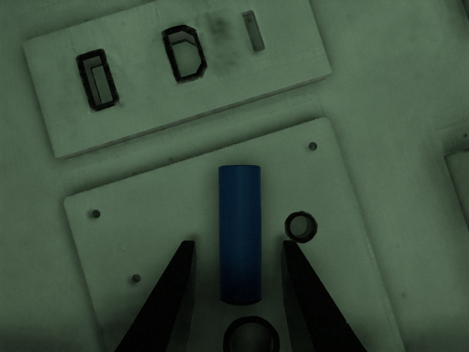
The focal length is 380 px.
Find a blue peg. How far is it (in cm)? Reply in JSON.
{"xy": [232, 235], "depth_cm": 13.4}
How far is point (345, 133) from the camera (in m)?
0.16
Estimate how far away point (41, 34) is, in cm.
16.1
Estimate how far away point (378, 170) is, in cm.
15.9
